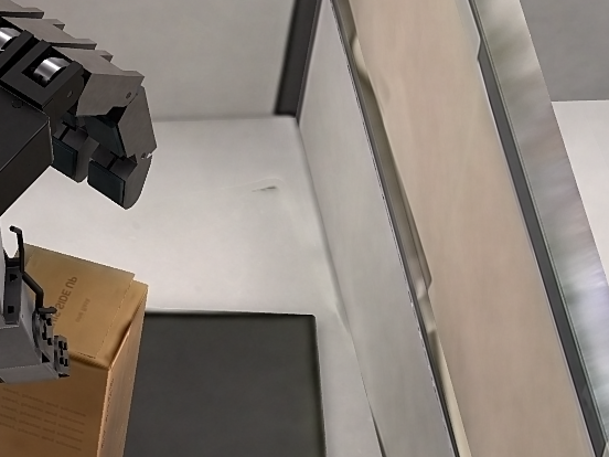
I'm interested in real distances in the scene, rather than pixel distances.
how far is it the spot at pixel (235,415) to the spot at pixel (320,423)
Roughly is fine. approx. 5 centimetres
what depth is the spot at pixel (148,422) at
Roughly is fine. approx. 246 centimetres
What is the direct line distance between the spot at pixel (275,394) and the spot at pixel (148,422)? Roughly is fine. approx. 8 centimetres
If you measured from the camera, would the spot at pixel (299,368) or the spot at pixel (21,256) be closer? the spot at pixel (21,256)
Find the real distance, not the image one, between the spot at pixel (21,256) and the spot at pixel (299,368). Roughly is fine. approx. 44 centimetres
